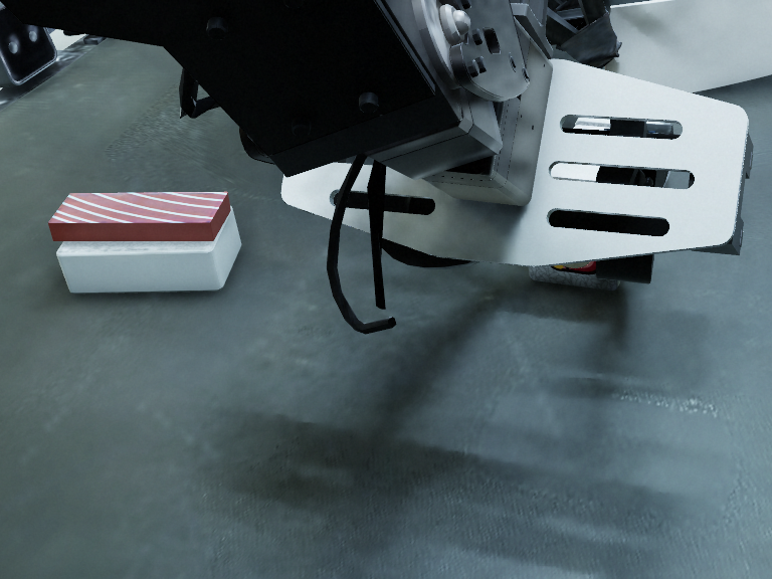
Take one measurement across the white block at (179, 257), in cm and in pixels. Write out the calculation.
True span ≈ 7.8 cm
Edges: (66, 281), (241, 245)
Apparent span = √((241 - 66)² + (281 - 245)²) = 179 px
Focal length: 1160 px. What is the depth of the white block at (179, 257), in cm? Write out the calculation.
Depth = focal length · true span / apparent span = 1160 · 7.8 / 179 = 50.5 cm
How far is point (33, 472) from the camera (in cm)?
42.4
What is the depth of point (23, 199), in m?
0.592
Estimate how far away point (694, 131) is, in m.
0.347
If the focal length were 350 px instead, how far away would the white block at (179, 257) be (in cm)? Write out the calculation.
Depth = focal length · true span / apparent span = 350 · 7.8 / 179 = 15.3 cm
